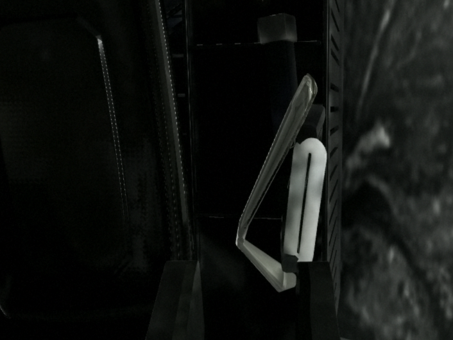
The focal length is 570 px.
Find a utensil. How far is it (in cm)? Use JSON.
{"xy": [303, 155], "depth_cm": 19.8}
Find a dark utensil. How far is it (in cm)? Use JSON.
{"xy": [277, 32], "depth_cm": 19.5}
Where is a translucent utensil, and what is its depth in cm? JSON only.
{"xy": [261, 187], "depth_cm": 21.8}
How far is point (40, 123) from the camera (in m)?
0.294
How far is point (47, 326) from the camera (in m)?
0.313
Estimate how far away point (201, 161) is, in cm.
26.1
